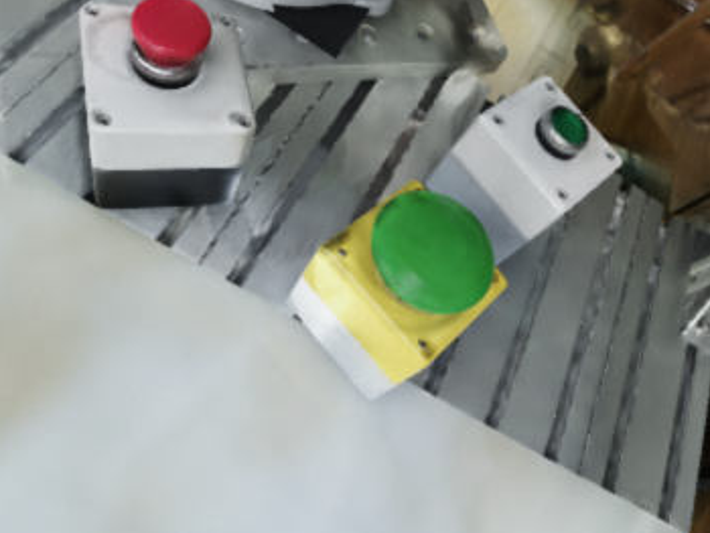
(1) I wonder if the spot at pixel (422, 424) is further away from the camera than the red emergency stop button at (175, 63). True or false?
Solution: true
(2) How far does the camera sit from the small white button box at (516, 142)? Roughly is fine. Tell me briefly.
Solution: The camera is 0.34 metres from the small white button box at (516, 142).
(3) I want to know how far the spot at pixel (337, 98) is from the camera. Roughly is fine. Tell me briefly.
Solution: Approximately 0.41 metres.
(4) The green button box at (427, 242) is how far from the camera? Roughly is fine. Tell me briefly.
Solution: Maybe 0.27 metres.
